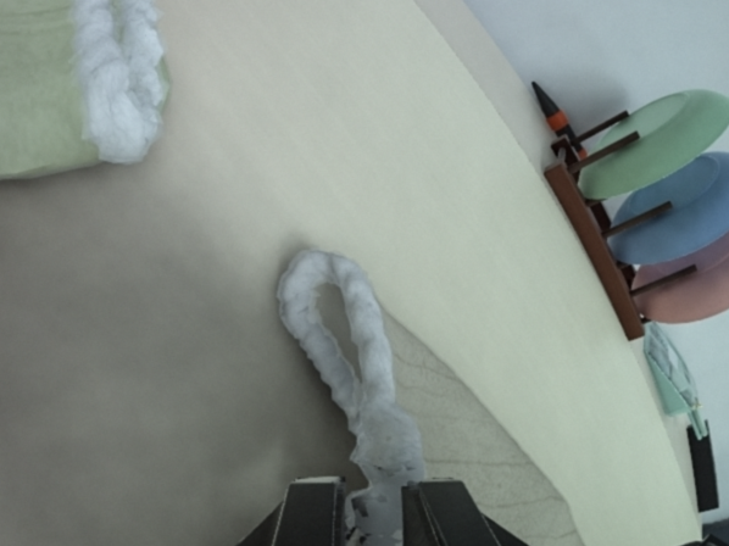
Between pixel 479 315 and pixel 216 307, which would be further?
pixel 479 315

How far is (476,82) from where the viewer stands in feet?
1.173

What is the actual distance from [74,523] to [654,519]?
19.16 inches

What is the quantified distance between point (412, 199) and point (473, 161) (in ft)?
0.310

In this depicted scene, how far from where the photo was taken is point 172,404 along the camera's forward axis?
0.316 ft

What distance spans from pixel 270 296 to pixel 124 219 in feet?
0.152

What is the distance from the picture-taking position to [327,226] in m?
0.157

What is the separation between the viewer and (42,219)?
86 millimetres

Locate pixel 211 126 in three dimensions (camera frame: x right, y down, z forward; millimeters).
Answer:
(-49, -46, 134)

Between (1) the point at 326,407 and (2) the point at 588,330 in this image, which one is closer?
(1) the point at 326,407

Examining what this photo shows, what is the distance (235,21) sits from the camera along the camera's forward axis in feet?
0.526

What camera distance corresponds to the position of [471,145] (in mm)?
286

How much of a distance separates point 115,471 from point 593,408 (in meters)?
0.306

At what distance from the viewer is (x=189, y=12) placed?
0.468ft

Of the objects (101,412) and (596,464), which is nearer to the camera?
(101,412)

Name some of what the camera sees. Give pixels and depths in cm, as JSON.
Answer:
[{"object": "green dustpan", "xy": [677, 399], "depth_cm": 48.2}, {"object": "dark brown plate rack", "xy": [586, 218], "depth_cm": 40.1}, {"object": "green plate", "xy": [675, 135], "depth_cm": 31.1}, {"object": "black rectangular block", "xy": [711, 495], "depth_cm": 58.0}]

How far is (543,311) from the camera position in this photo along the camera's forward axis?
27.4 cm

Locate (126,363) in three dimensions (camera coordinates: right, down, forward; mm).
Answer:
(-53, 21, 91)
